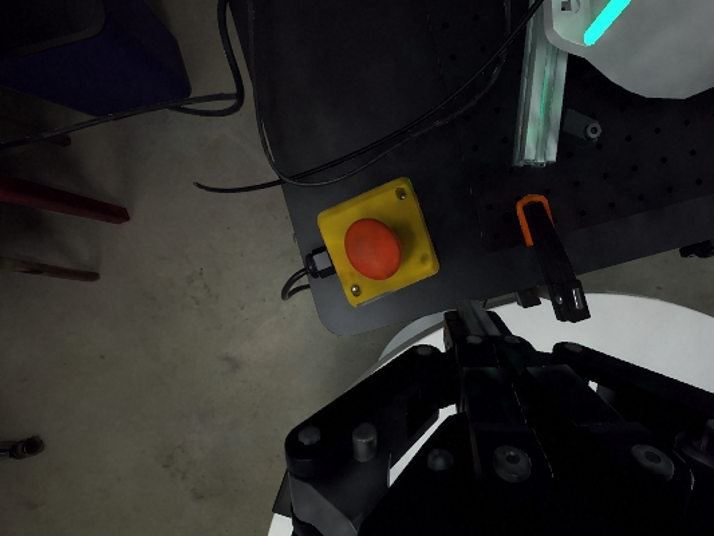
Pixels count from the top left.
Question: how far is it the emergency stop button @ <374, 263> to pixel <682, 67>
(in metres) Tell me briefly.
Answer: Measured point to point, the emergency stop button @ <374, 263> and pixel <682, 67> are 0.24 meters apart.

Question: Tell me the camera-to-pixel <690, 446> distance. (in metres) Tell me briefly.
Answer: Pixel <690, 446> appears at a camera distance of 0.08 meters.

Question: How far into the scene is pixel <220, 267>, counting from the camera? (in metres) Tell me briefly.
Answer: The estimated depth of pixel <220, 267> from the camera is 1.19 meters.

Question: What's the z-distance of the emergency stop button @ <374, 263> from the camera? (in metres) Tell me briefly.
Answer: The range from the camera to the emergency stop button @ <374, 263> is 0.20 meters.

